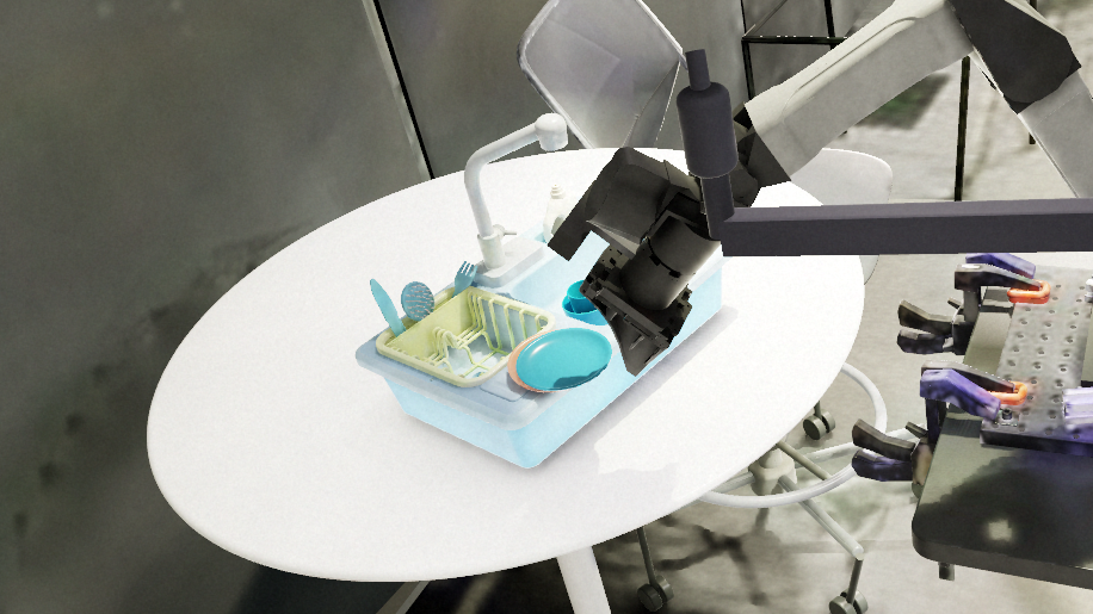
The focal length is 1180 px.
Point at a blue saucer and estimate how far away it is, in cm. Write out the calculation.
Location: (576, 367)
Opposite edges: (516, 371), (611, 347)
Apparent size = sqrt((611 - 516)^2 + (371 - 347)^2) = 98 px
Actual size ≈ 10.0 cm
Depth = focal length * actual size / apparent size = 1180 * 10.0 / 98 = 120.4 cm
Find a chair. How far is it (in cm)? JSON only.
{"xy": [605, 56], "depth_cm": 209.8}
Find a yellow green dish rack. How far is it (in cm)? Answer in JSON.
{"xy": [439, 327], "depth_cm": 135.8}
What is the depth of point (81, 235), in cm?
184.8
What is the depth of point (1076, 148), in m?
1.024
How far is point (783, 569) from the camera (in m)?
2.538
